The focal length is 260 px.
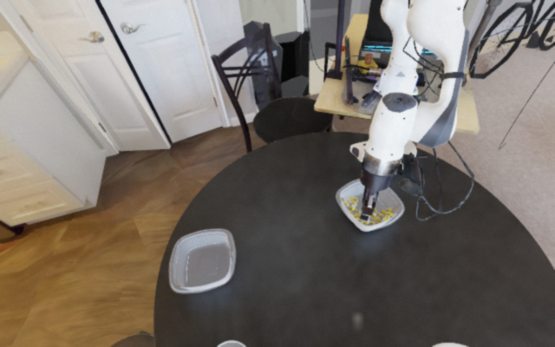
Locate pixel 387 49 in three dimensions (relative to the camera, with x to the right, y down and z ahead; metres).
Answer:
(0.569, -0.646, 1.365)

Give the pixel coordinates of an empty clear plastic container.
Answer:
[195, 269]

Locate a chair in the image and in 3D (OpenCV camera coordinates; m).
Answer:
[277,122], at (-0.003, -0.315, 1.635)

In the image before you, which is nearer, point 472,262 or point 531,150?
point 472,262

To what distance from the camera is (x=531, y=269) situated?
2.223 ft

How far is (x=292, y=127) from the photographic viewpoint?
159.9 cm

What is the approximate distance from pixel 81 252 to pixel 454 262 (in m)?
1.979

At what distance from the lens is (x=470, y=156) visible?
192.4 centimetres

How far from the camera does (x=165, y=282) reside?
73.4cm

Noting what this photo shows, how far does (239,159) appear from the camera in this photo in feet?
3.398

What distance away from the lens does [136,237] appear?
1705mm

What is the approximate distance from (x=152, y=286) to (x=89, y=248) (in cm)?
55.5

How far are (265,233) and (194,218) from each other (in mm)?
248

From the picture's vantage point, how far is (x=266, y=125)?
1629 millimetres

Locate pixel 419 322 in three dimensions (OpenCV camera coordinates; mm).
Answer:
(335, 351, 620)

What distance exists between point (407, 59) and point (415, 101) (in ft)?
1.949

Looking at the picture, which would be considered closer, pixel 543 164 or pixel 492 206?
pixel 492 206

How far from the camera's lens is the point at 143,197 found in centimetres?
192.9

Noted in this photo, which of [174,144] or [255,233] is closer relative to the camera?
[255,233]
